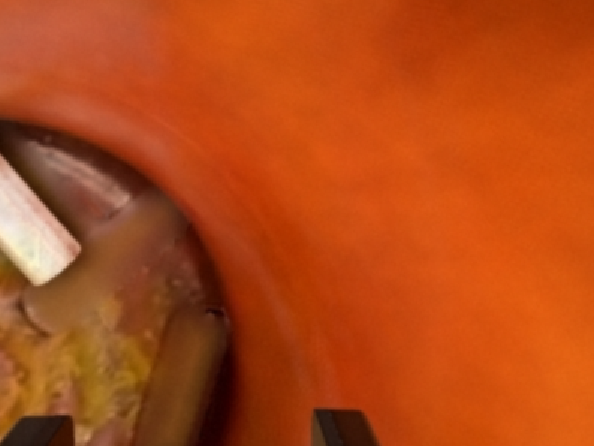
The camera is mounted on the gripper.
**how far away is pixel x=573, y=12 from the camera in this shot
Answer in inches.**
3.7 inches.

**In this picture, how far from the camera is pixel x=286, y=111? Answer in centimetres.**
16.1 centimetres.

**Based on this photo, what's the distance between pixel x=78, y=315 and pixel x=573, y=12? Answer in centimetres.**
23.0 centimetres.

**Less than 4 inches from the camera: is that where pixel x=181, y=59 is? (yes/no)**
No.

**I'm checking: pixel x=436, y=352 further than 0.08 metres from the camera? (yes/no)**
Yes.

